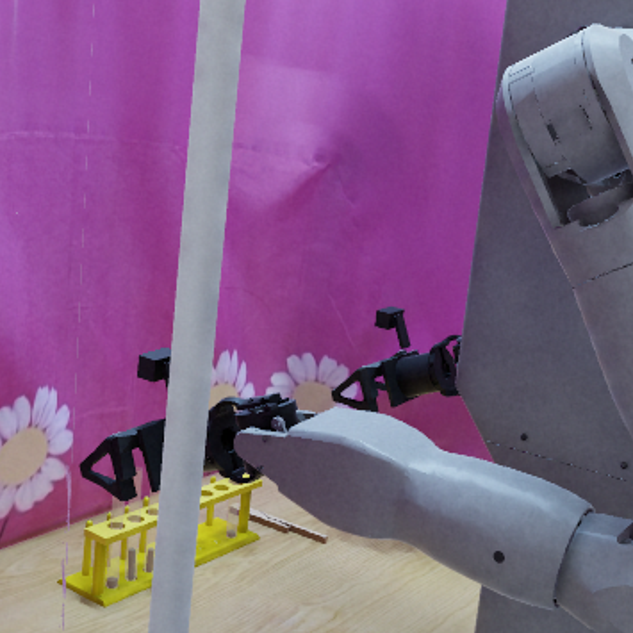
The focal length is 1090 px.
Q: hey which is further back, the spot at column 245, row 624 or the spot at column 302, row 175
Reply in plain English.
A: Between the spot at column 245, row 624 and the spot at column 302, row 175, the one lying at greater depth is the spot at column 302, row 175.
Q: Find the real distance, not the image one, between the spot at column 245, row 624 and the wooden test tube holder at column 259, row 516. (in centimeters) Reply in plain English.
A: From the spot at column 245, row 624 to the wooden test tube holder at column 259, row 516 it is 30 centimeters.
Q: Taking depth into account, what's the distance between the spot at column 302, row 175 and the spot at column 296, row 628, in centimeters? Reply in plain English.
A: The Euclidean distance from the spot at column 302, row 175 to the spot at column 296, row 628 measures 76 centimeters.
Q: How far away does the spot at column 25, row 164 sit from the point where this was shot, in centimeters? Reply in plain English.
A: The distance between the lens and the spot at column 25, row 164 is 136 centimeters.
